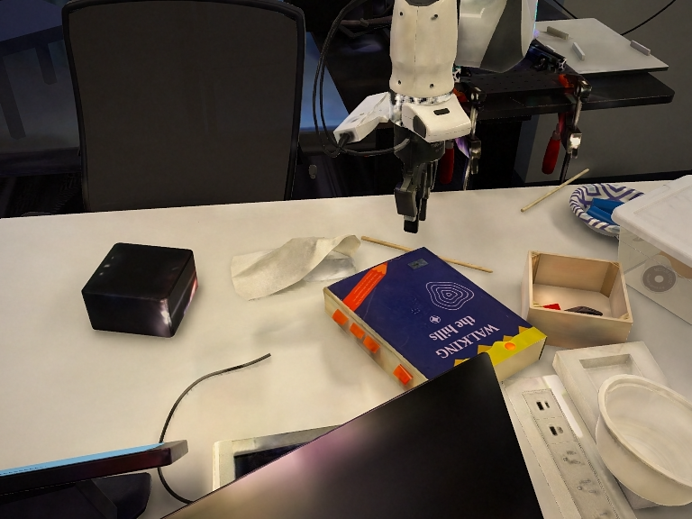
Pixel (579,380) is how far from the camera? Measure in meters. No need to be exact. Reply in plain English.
Along the camera's viewing axis, pixel (579,380) is 0.83 m out.
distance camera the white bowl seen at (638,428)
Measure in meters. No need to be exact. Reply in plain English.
In this image, the depth of the white bowl seen at (638,428) is roughly 0.77 m.
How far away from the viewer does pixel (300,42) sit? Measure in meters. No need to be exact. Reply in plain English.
Pixel (300,42) sits 1.22 m from the camera.
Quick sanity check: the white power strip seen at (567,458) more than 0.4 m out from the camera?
Yes.
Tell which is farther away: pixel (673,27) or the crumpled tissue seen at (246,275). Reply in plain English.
Of pixel (673,27) and the crumpled tissue seen at (246,275), the one sitting further away is pixel (673,27).
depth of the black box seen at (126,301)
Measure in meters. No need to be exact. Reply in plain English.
Seen from the camera, the black box seen at (126,301) lies at a depth of 0.88 m.
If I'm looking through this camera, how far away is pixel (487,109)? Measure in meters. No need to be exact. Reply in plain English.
In camera coordinates, pixel (487,109) has a depth of 1.17 m.
